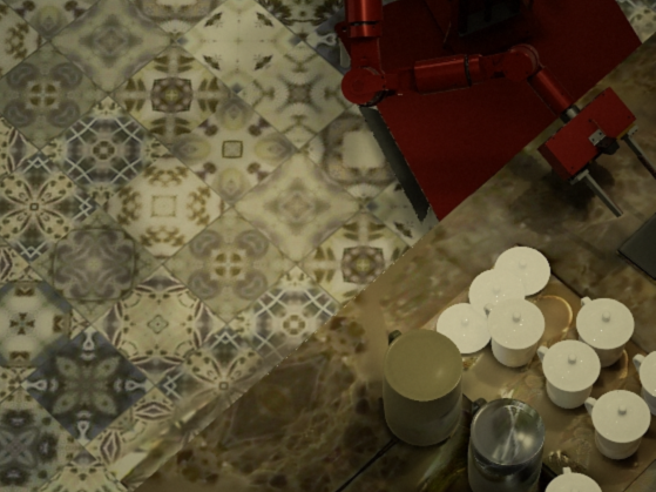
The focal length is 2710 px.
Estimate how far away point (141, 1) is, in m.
6.06
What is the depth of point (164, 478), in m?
4.60
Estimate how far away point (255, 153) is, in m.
5.85
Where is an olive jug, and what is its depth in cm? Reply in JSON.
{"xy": [427, 412], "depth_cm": 449.0}
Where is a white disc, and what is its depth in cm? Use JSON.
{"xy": [515, 263], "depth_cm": 474.7}
